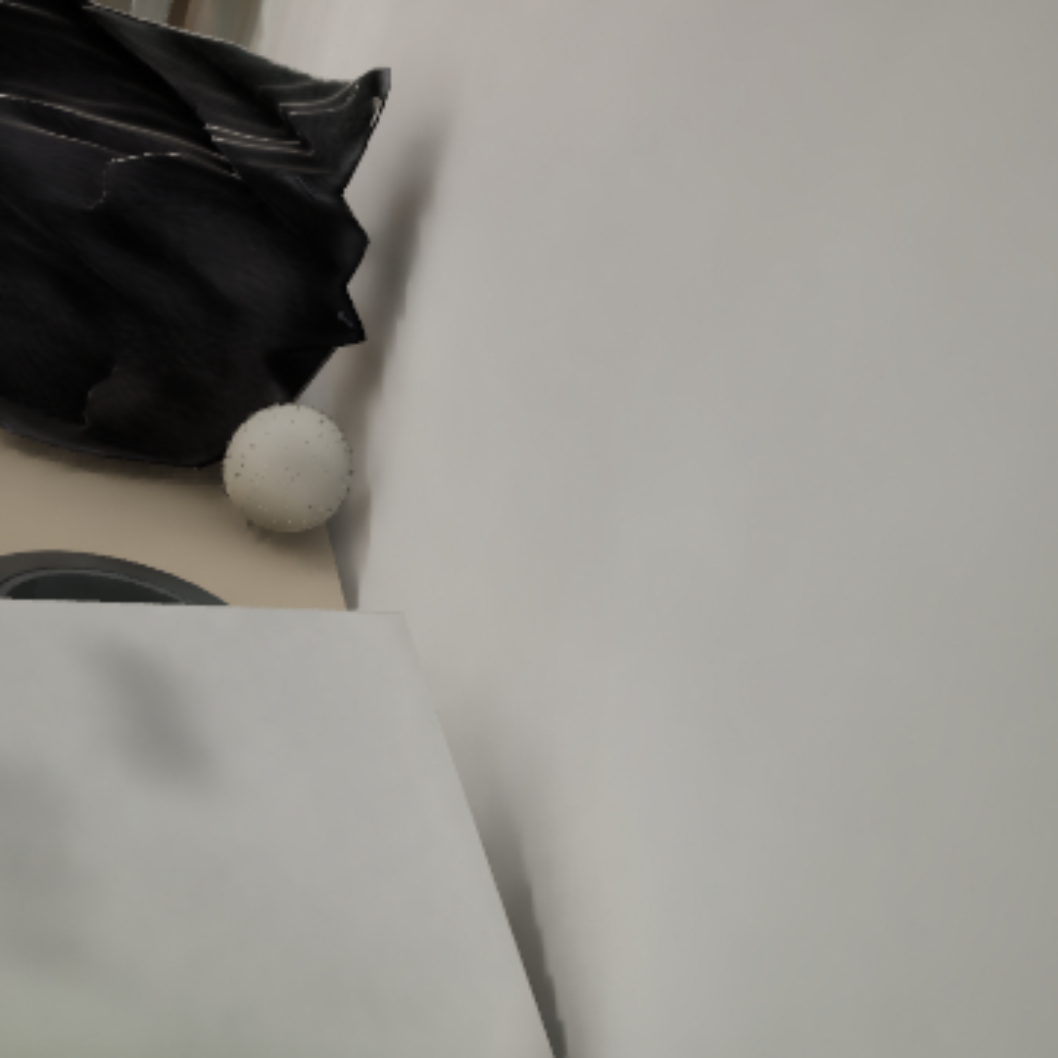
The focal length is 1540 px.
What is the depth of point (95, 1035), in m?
0.203
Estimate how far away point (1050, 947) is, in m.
0.142
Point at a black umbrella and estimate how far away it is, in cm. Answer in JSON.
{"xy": [124, 318], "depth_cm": 47.2}
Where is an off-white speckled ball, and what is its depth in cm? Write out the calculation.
Position in the image: (307, 486)
Endpoints: (224, 467), (352, 467)
Apparent span = 352 - 224 = 128 px
Real span ~ 3.8 cm
Depth = focal length * real span / apparent span = 1540 * 3.8 / 128 = 45.7 cm
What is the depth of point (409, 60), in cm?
55.5
